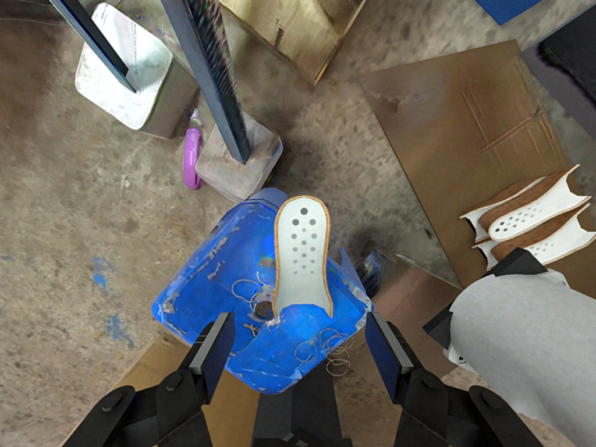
Q: How far does the flat brown cardboard sheet at [465, 128] lie from the point of view of this shot? A rough figure will do. Say it as you would aloud.
A: fifteen inches
Q: Measure the straight-line distance from point [312, 226] to the flat brown cardboard sheet at [465, 128]. A rough figure will do. Say it as you would aloud.
A: eighteen inches
Q: Would point [310, 66] be more than 8 inches from the camera in this shot?
A: yep
